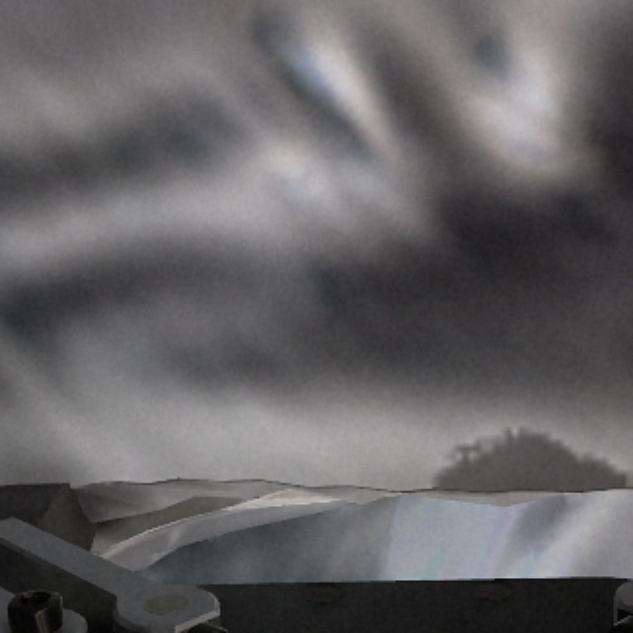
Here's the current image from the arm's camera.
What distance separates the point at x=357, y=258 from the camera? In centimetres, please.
18.4
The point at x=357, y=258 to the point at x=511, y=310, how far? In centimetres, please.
2.6
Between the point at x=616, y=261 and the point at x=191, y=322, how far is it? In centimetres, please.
6.7
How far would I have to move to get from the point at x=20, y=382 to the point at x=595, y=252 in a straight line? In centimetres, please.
9.4
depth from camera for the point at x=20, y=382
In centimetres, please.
18.9
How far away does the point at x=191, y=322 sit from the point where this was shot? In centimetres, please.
18.5
